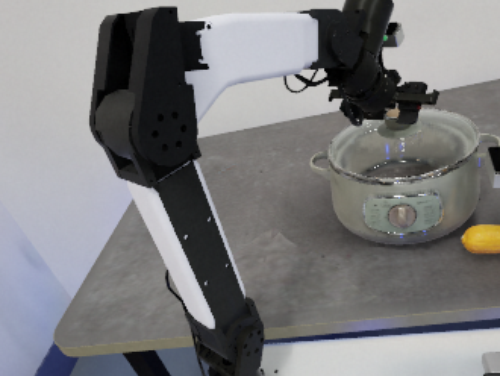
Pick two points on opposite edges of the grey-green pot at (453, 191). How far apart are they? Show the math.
Actual size ≈ 23.0 cm
Opposite edges: (332, 199), (478, 193)
Apparent size = sqrt((478 - 332)^2 + (199 - 193)^2) = 146 px
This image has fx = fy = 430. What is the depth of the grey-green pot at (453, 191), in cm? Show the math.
Depth = focal length * actual size / apparent size = 430 * 23.0 / 146 = 67.7 cm
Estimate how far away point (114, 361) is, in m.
1.701
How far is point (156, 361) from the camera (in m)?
0.885
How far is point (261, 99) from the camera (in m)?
1.225
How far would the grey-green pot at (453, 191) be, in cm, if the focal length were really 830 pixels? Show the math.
Depth = focal length * actual size / apparent size = 830 * 23.0 / 146 = 130.8 cm
